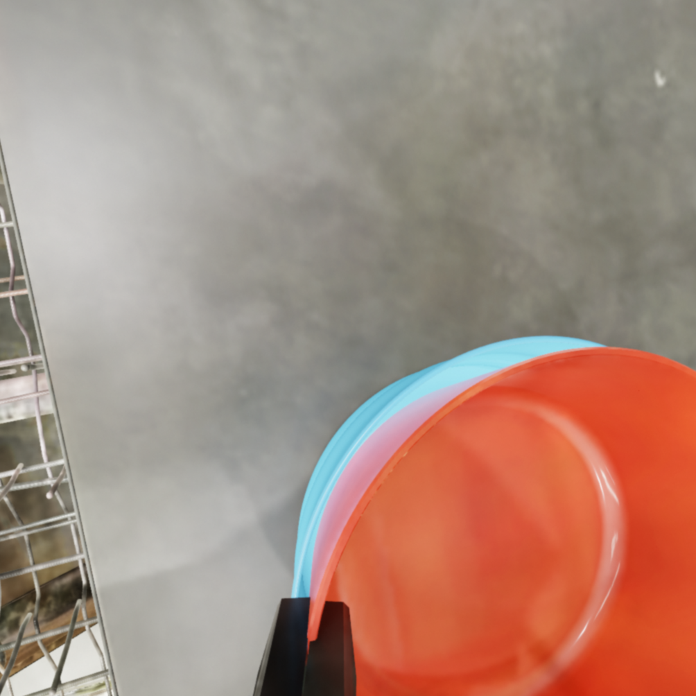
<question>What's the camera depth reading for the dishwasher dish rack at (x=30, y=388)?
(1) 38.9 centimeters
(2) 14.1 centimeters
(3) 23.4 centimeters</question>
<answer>(1)</answer>
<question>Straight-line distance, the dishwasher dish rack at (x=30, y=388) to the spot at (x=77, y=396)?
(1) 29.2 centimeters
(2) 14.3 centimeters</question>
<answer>(1)</answer>
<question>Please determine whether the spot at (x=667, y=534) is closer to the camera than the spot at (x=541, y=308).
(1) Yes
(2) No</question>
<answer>(1)</answer>
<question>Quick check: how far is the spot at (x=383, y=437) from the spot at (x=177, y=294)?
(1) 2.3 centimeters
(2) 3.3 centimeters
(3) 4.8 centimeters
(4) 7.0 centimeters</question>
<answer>(4)</answer>
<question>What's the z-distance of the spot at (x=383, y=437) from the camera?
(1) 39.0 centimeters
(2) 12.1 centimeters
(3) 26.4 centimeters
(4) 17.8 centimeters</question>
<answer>(2)</answer>
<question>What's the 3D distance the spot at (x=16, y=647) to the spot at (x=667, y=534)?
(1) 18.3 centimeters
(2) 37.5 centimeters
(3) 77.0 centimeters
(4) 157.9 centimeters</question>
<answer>(2)</answer>
